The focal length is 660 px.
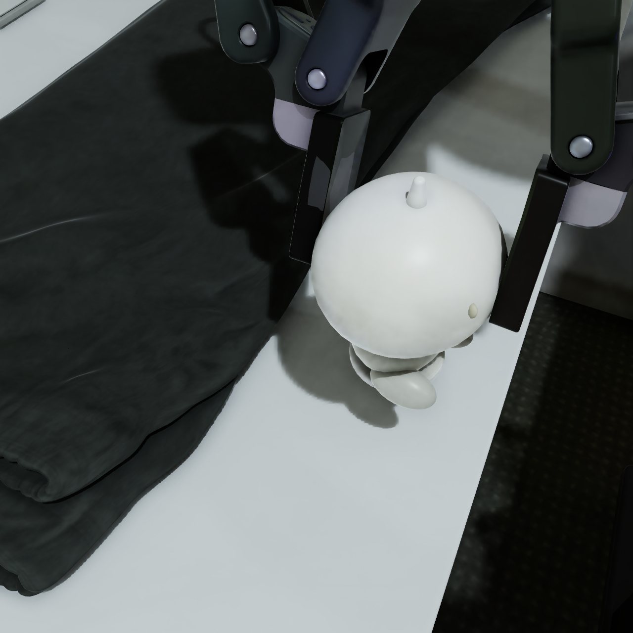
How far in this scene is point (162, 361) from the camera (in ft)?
0.67

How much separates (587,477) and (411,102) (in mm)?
1127

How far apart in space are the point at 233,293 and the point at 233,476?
6.6cm

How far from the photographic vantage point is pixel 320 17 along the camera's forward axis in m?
0.14

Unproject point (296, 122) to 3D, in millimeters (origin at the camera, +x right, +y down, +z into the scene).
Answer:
(-5, -47, 160)

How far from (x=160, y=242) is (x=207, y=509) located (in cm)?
9.9

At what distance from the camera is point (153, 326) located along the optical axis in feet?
0.70

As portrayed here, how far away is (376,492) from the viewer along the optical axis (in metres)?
0.20

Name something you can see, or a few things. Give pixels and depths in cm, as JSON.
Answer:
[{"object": "small white round figurine", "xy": [371, 257], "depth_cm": 14.5}]

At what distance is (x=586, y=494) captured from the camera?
124.3cm

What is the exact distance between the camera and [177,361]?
20.6 cm

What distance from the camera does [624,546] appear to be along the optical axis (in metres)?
1.07

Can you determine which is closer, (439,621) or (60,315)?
(60,315)

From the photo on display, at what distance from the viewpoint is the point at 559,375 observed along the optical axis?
56.84 inches

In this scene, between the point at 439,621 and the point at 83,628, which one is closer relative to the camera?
the point at 83,628

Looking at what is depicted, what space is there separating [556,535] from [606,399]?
14.09 inches

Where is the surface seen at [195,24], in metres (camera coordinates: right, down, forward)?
(-0.070, -0.169, 0.384)

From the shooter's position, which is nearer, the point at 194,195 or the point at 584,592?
the point at 194,195
